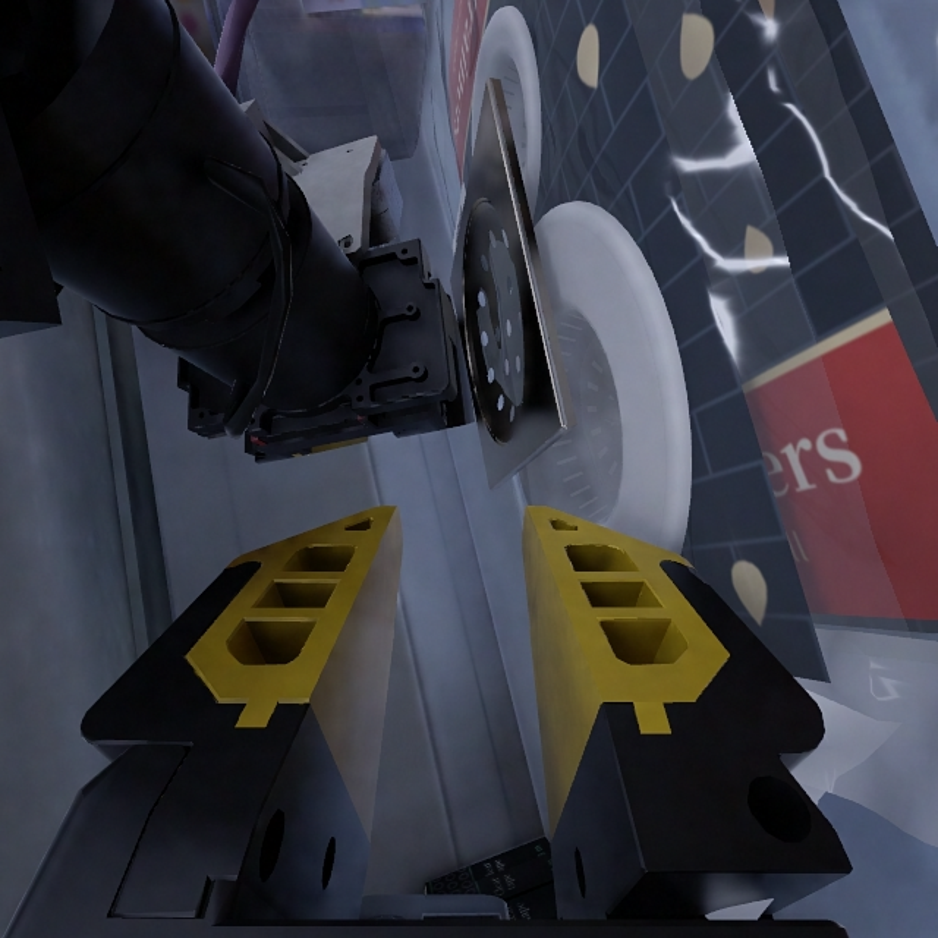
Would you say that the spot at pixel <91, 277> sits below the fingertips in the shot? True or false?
False
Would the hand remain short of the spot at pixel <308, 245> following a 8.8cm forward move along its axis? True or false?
False
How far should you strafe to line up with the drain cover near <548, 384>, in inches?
right: 0.8
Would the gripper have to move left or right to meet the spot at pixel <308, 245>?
left
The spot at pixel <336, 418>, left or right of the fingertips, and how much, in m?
left: 0.044
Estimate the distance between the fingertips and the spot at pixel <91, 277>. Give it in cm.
9.2
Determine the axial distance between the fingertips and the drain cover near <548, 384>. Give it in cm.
2.3
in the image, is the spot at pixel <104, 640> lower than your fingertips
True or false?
True
